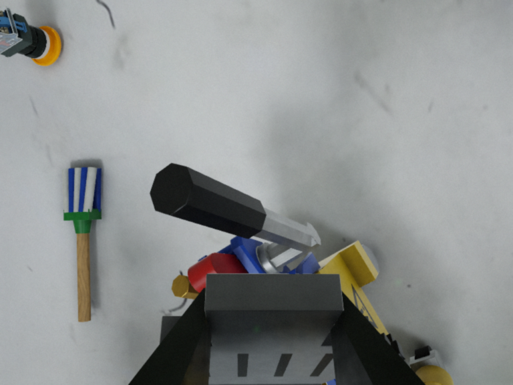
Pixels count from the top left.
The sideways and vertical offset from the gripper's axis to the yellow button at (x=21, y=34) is 0.227 metres left and 0.020 metres down.
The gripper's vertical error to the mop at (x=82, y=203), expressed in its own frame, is 0.169 metres down.
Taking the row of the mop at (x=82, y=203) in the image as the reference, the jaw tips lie below it.
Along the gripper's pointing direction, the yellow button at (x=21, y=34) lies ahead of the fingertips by 0.372 metres.
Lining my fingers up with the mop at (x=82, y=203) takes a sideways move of 0.177 metres left.
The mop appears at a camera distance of 0.457 metres.
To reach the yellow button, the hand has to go left.
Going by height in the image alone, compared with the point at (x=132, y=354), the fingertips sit higher.
